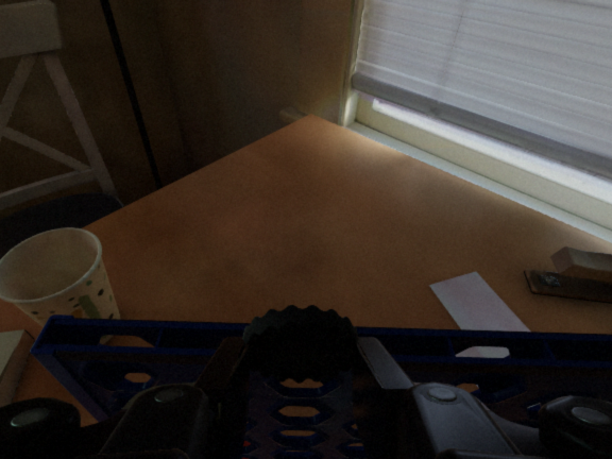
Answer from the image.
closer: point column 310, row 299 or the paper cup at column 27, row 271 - The paper cup at column 27, row 271
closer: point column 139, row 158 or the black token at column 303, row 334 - The black token at column 303, row 334
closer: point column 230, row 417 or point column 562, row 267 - Point column 230, row 417
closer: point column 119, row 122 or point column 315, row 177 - Point column 315, row 177
